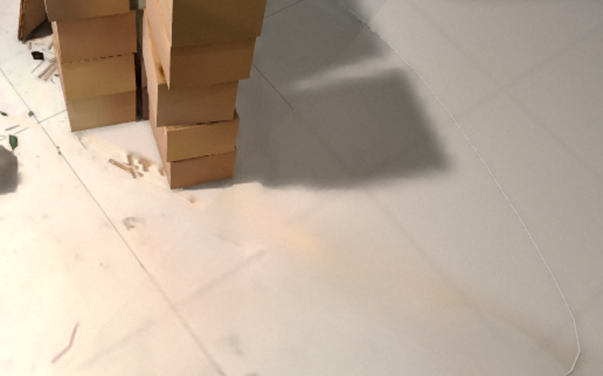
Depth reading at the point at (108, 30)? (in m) Estimated at 1.98 m.
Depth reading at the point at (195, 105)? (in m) Estimated at 1.95 m.
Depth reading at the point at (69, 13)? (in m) Estimated at 1.86 m.
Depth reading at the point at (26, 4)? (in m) Estimated at 2.32 m.
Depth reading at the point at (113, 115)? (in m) Estimated at 2.34 m.
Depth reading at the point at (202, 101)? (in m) Estimated at 1.94 m.
